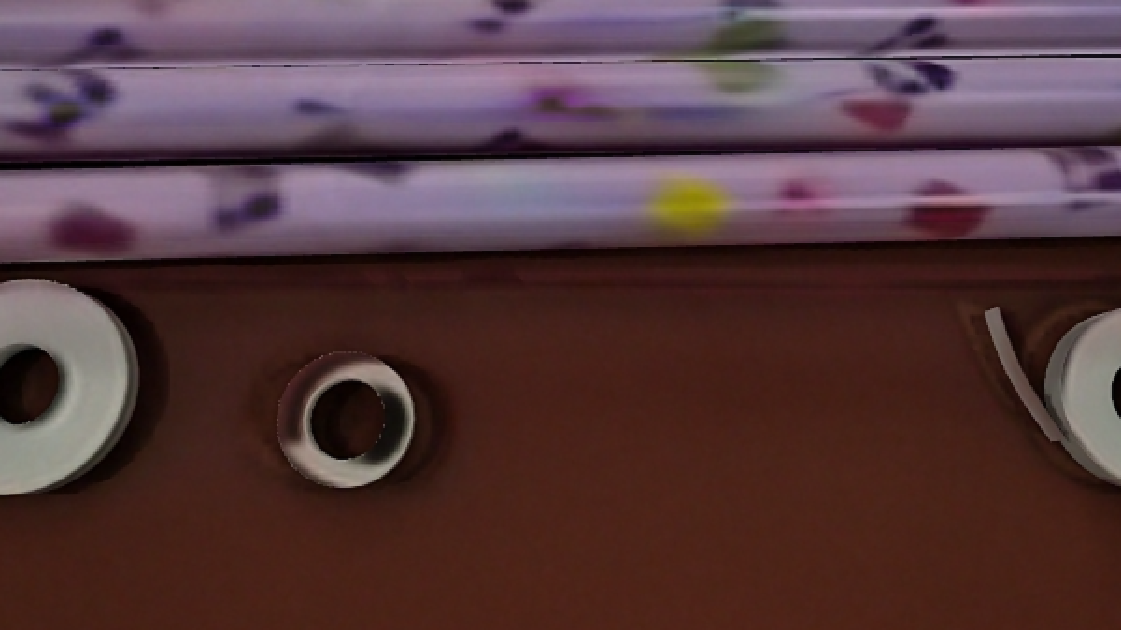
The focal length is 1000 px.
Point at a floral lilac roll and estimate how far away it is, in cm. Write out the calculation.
Pixel: (486, 199)
Edges: (572, 157), (574, 248)
Size in the image = √((574 - 572)² + (248 - 157)²) = 91 px
Actual size ≈ 2.8 cm
Depth = focal length × actual size / size in the image = 1000 × 2.8 / 91 = 30.8 cm
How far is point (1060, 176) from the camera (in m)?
0.31
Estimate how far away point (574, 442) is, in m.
0.32
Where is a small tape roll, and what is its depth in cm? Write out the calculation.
Pixel: (324, 367)
Edges: (276, 419), (414, 419)
Size in the image = 414 - 276 = 138 px
Actual size ≈ 4.2 cm
Depth = focal length × actual size / size in the image = 1000 × 4.2 / 138 = 30.4 cm
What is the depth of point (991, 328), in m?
0.33
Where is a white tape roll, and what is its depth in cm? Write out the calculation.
Pixel: (1106, 337)
Edges: (1111, 310), (1111, 483)
Size in the image = 483 - 310 = 173 px
Actual size ≈ 5.3 cm
Depth = focal length × actual size / size in the image = 1000 × 5.3 / 173 = 30.6 cm
